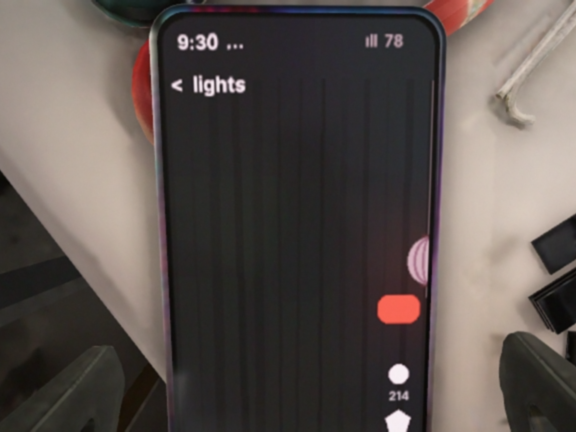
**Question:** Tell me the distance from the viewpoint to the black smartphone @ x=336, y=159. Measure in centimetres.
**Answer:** 10.3 cm.

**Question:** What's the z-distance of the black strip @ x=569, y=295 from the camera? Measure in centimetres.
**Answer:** 11.6 cm.

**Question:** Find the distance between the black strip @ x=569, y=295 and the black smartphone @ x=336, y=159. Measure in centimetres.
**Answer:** 7.9 cm.

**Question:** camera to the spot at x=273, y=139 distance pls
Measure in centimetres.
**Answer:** 10.3 cm.

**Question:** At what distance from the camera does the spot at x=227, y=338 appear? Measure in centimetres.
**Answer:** 11.0 cm.

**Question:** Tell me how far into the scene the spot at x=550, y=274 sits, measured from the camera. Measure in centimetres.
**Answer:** 12.0 cm.

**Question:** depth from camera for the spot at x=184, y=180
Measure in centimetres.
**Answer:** 10.5 cm.

